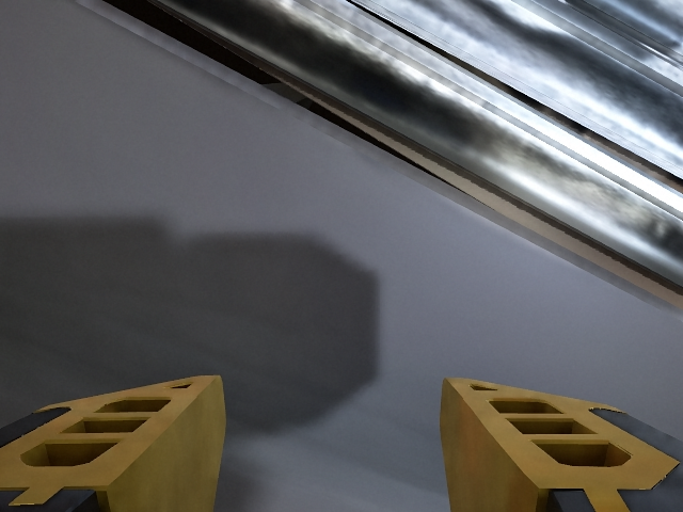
In camera coordinates, the metal moulding strip seen at (x=496, y=133) has a depth of 165 millimetres.
The spot at (x=521, y=68) is at a depth of 157 millimetres.
The camera's distance to the spot at (x=589, y=50) is greater than its distance to the spot at (x=81, y=454) by 83 millimetres.
